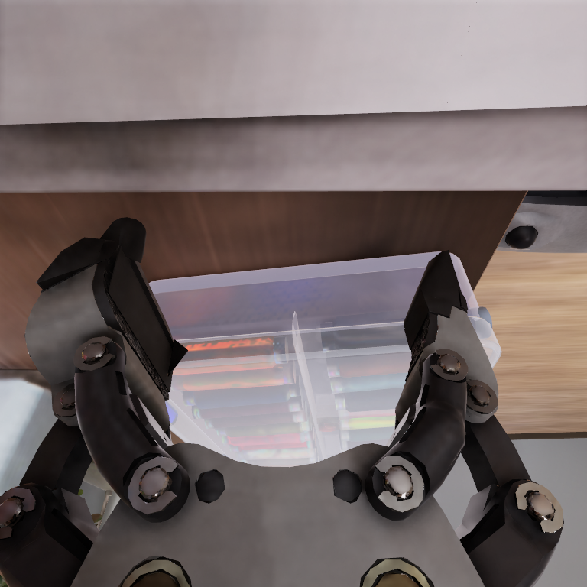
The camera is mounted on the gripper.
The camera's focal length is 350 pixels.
Depth reading at pixel (138, 423), in cm?
6.9
How far away from the viewer does pixel (94, 341) sit, in cm?
7.9
the depth at pixel (38, 527), in cm?
6.6
What distance is pixel (146, 269) from the camera at, in cm?
16.7
Pixel (143, 455) is it farther from camera than pixel (31, 291)? (Y/N)
N.
What's the range from the camera to pixel (1, 522), in cm?
6.6
How much distance lies between pixel (31, 291) and pixel (146, 269), point to point, in cm?
6.7
